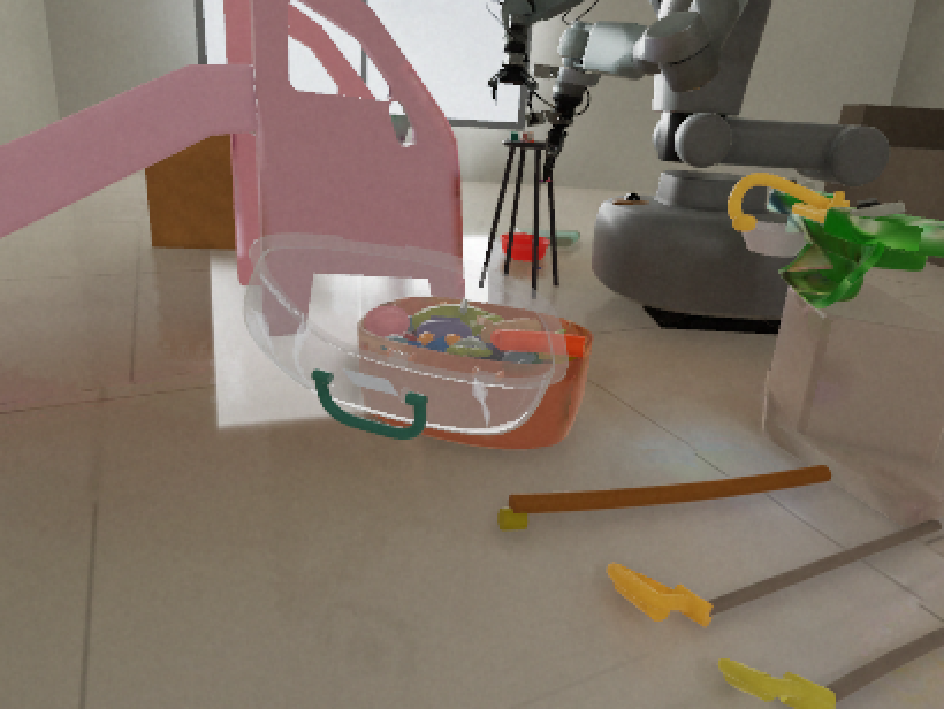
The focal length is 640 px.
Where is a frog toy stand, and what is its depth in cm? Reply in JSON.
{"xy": [933, 461], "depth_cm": 91.1}
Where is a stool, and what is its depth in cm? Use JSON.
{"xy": [521, 164], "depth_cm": 175.7}
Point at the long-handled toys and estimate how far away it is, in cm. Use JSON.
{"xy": [650, 597], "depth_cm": 59.8}
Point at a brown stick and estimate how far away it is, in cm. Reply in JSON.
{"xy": [744, 484], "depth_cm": 84.2}
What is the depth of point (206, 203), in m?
1.976
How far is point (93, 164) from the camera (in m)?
1.089
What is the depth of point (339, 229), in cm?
131.6
